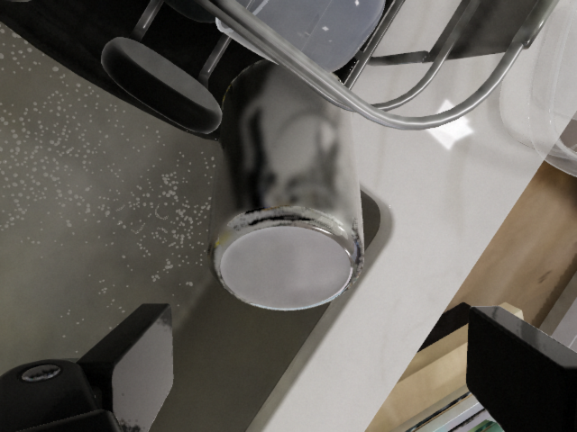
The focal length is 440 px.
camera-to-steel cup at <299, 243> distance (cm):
14.4
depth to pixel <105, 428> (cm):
4.3
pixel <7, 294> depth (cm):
45.6
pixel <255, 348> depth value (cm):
37.7
